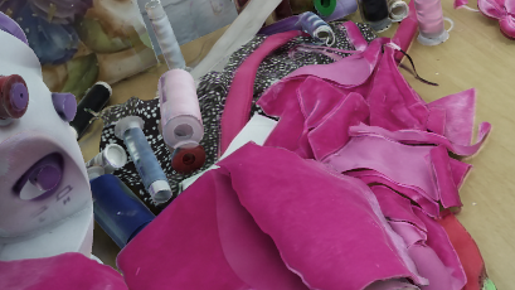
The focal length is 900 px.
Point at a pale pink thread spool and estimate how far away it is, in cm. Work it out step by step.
Position in the image: (178, 127)
Opposite edges: (159, 111), (198, 103)
Size in the image = sqrt((198 - 159)^2 + (111 - 103)^2) = 40 px
Real size: about 2.4 cm
Depth = focal length * real size / size in the image = 900 * 2.4 / 40 = 54.0 cm
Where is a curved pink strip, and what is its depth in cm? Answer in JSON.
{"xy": [233, 104], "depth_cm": 56.5}
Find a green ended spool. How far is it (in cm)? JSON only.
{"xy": [317, 3], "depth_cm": 67.4}
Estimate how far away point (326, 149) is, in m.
0.517
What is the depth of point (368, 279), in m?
0.408
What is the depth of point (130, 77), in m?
0.691
